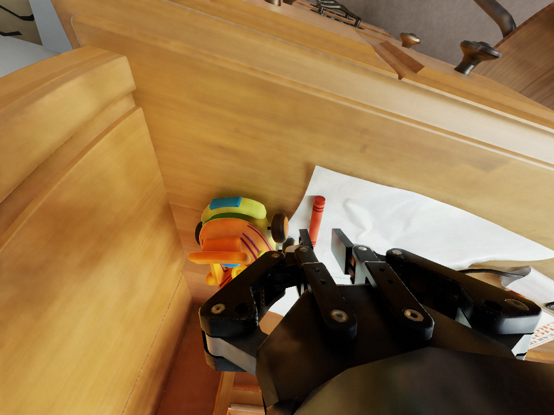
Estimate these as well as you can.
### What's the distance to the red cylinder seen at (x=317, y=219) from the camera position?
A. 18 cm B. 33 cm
A

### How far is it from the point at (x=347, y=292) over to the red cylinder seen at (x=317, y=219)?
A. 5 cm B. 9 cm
B

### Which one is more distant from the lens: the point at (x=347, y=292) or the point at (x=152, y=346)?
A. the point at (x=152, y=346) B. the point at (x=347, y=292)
A

